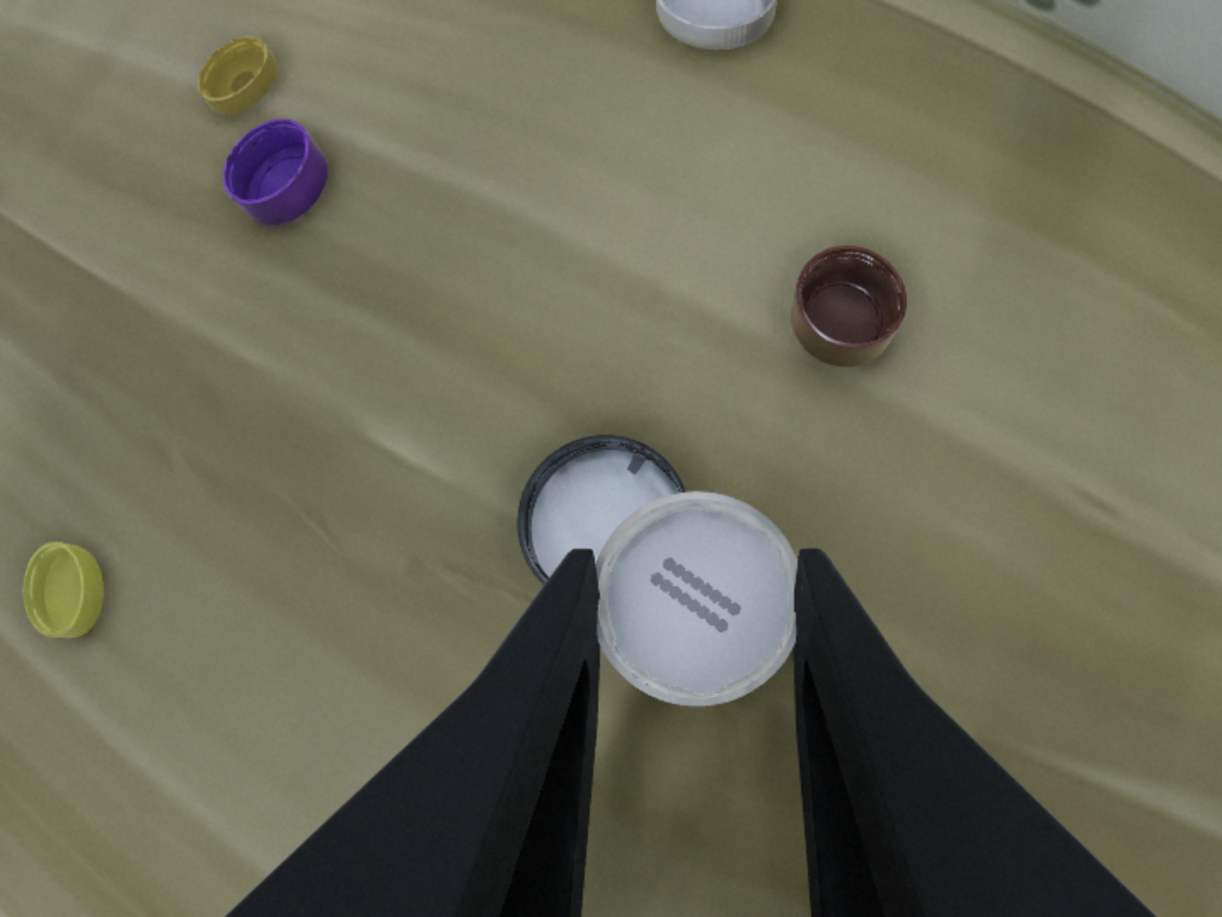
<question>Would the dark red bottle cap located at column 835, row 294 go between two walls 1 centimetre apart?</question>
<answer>no</answer>
